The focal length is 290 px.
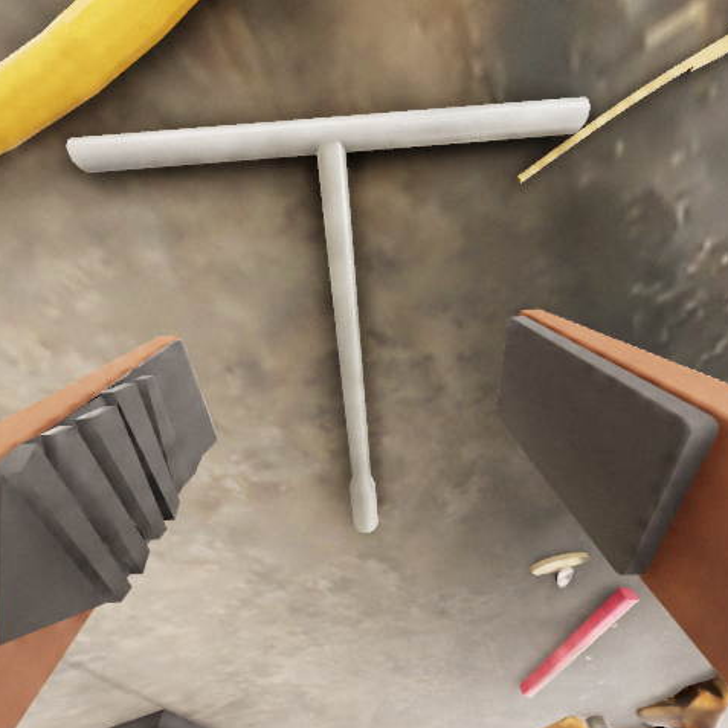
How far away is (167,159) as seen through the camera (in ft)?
0.296

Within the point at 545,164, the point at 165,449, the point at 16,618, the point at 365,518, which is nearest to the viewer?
the point at 16,618

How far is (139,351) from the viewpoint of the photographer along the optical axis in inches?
2.07

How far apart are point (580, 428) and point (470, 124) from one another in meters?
0.101

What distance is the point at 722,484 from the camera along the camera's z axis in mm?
31

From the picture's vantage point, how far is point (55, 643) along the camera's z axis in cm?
3.7

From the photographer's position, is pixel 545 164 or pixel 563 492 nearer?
pixel 563 492

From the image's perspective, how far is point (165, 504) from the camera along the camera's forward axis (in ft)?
0.167

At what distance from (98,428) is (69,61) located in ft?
0.380

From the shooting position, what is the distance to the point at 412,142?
0.093m

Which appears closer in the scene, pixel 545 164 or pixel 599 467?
pixel 599 467

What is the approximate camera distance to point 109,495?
0.130 feet

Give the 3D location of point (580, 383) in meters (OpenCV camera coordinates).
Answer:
(0.032, 0.002, 0.043)

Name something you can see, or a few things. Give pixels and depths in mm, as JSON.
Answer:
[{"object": "yellow hose", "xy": [101, 19], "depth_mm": 69}, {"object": "orange rag", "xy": [682, 727], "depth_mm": 353}]

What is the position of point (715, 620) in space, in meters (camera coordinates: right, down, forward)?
(0.037, 0.026, 0.034)

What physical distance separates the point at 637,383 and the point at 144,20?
0.476ft

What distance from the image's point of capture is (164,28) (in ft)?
0.247

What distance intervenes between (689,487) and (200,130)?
139mm
